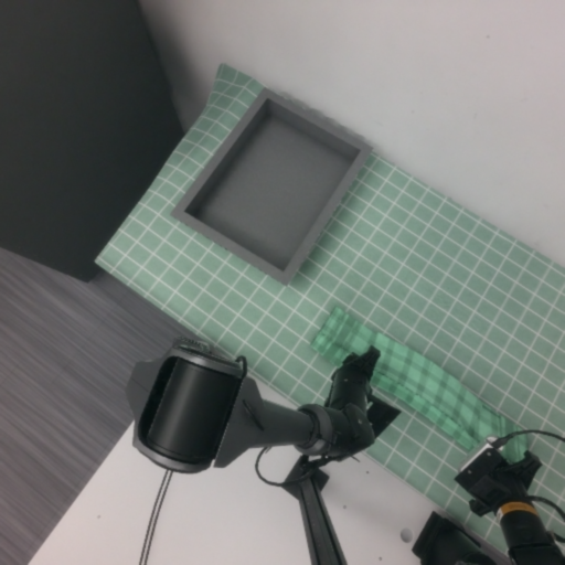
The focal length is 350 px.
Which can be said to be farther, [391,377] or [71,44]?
[71,44]

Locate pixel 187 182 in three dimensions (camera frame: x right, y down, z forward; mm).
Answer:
(-225, -236, 830)

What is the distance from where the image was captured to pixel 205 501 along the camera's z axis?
2.275 ft

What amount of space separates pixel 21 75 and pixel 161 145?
591mm

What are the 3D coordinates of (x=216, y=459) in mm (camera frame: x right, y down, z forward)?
(-57, 153, 305)

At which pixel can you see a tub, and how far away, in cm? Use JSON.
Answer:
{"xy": [279, 148], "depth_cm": 85.3}

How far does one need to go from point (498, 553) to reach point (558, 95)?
1616 mm

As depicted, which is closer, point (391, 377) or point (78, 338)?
point (391, 377)

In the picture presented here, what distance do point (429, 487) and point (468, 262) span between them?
0.490m

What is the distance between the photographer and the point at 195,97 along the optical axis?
117.5 cm

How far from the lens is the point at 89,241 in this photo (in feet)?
4.324

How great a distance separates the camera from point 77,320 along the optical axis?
148.7 centimetres

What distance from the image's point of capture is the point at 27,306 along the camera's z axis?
149.2 cm

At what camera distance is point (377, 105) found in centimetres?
74.5

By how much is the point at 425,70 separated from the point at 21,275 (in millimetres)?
1682

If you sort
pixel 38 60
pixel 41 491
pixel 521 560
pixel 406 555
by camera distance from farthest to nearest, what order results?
pixel 41 491 → pixel 38 60 → pixel 406 555 → pixel 521 560

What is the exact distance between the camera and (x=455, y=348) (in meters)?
0.770

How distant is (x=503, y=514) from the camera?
520mm
